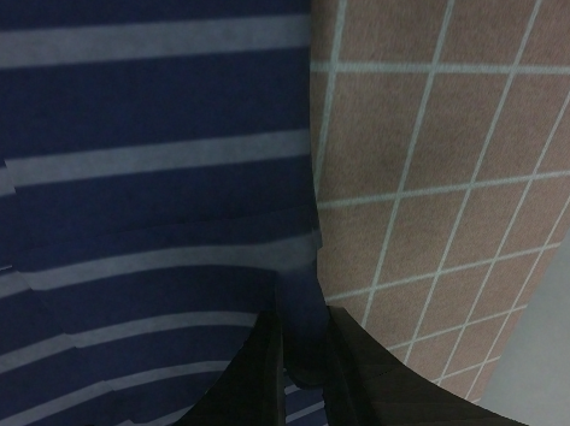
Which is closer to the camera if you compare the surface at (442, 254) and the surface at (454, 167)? surface at (454, 167)
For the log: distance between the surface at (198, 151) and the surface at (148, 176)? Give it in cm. 1.4
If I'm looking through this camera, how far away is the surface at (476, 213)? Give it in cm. 18.1
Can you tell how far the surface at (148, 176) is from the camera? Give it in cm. 9.3
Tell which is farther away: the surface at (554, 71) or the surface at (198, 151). surface at (554, 71)
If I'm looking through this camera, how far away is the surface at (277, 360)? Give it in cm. 8.3
